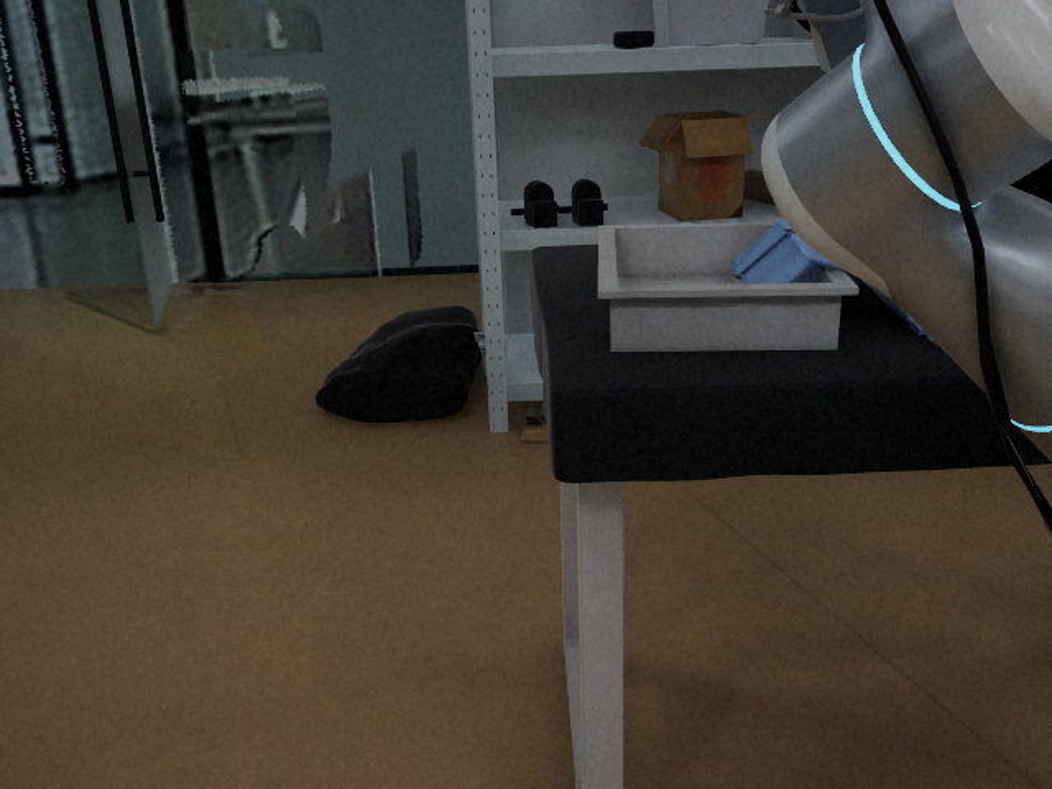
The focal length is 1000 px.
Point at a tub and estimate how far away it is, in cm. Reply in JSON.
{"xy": [643, 276], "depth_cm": 140.8}
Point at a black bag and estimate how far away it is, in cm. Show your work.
Pixel: (442, 382)
Edge pixels: (325, 375), (481, 358)
Size in pixels = √((481 − 325)² + (375 − 358)²) = 157 px
Physical size ≈ 49.4 cm
Depth = focal length × physical size ÷ size in pixels = 1000 × 49.4 ÷ 157 = 314.6 cm
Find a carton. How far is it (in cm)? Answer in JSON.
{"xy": [687, 196], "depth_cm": 264.6}
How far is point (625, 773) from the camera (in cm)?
156.4
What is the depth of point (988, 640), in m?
1.853
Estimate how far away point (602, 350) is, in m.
1.126
